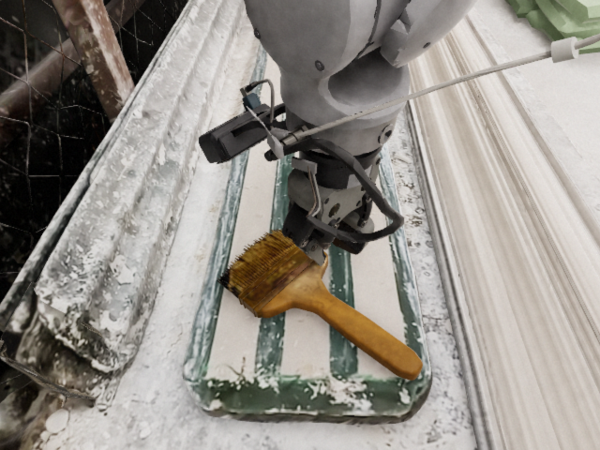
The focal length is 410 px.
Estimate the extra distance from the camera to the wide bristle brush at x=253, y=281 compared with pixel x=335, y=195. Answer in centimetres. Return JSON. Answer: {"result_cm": 11.4}
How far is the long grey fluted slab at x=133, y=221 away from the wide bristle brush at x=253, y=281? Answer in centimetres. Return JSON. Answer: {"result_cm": 16.2}
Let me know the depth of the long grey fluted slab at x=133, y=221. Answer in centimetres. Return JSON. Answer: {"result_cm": 46.1}
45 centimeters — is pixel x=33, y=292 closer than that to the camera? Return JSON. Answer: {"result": true}
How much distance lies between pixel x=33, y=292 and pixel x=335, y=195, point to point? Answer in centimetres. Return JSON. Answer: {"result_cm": 26.8}
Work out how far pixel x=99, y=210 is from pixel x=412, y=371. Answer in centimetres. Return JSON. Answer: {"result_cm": 34.6}
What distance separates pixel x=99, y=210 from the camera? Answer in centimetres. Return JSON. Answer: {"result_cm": 42.8}
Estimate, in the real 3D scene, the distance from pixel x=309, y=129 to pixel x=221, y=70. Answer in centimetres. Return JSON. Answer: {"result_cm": 66.4}
